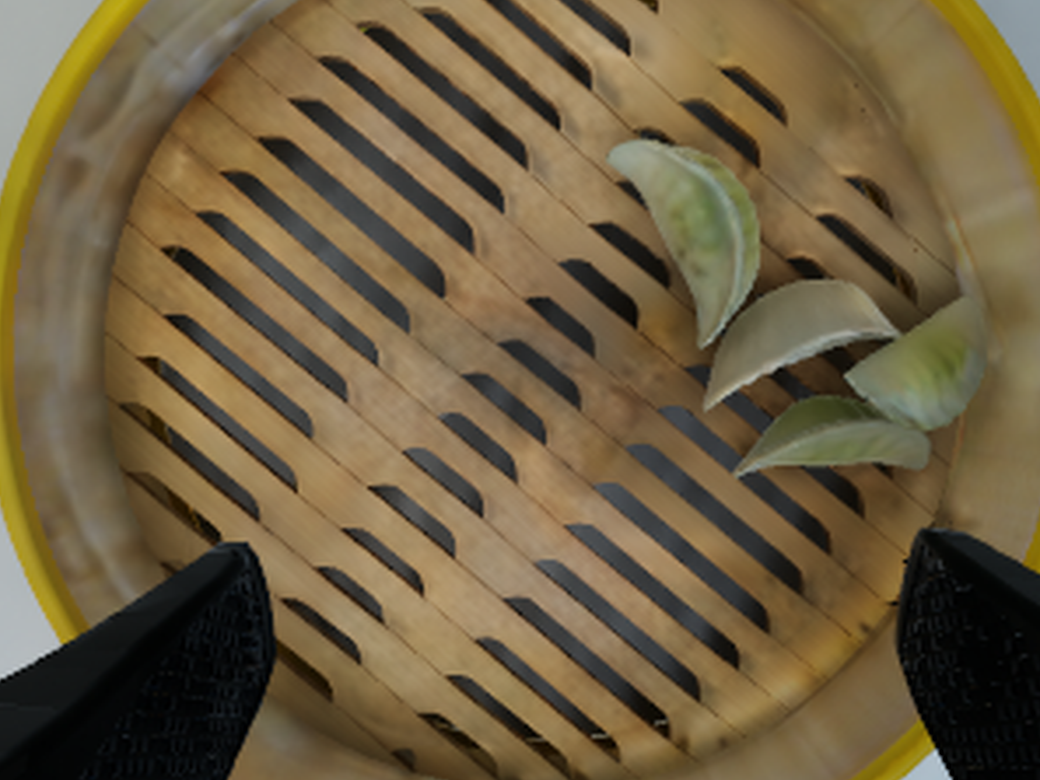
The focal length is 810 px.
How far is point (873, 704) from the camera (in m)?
0.208
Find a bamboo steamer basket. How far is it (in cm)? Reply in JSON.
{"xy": [971, 208], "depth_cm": 21.5}
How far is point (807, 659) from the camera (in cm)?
23.2
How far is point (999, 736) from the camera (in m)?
0.094
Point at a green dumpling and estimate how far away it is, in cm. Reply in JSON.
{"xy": [716, 208], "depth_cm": 20.1}
